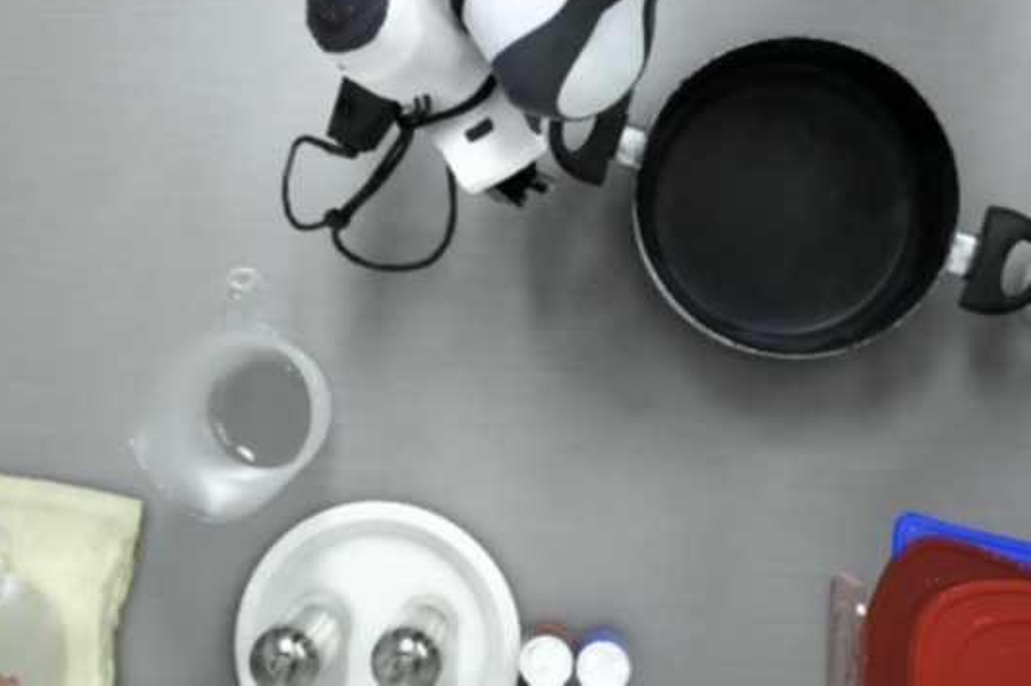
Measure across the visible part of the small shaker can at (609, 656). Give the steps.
Physical span ≈ 3.8 cm
Edges: (576, 656), (628, 656)
Apparent span = 628 - 576 = 52 px
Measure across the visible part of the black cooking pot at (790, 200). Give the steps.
Physical span ≈ 25.5 cm
Edges: (757, 38), (829, 355)
Apparent span = √((829 - 757)² + (355 - 38)²) = 325 px
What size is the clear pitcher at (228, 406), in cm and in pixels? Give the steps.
Physical span ≈ 13.6 cm
Edges: (153, 480), (292, 345)
Apparent span = √((292 - 153)² + (480 - 345)²) = 194 px
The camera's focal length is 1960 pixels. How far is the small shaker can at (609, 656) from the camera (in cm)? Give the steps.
Depth = focal length × physical span / apparent span = 1960 × 3.8 / 52 = 143.2 cm
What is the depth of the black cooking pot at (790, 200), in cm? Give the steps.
Depth = focal length × physical span / apparent span = 1960 × 25.5 / 325 = 153.8 cm
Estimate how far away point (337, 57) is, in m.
1.23
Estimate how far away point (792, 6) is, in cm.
158.8
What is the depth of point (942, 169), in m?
1.51
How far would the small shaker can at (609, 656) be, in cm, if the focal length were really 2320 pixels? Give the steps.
Depth = focal length × physical span / apparent span = 2320 × 3.8 / 52 = 169.5 cm
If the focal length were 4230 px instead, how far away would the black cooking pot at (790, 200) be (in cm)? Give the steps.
Depth = focal length × physical span / apparent span = 4230 × 25.5 / 325 = 331.9 cm
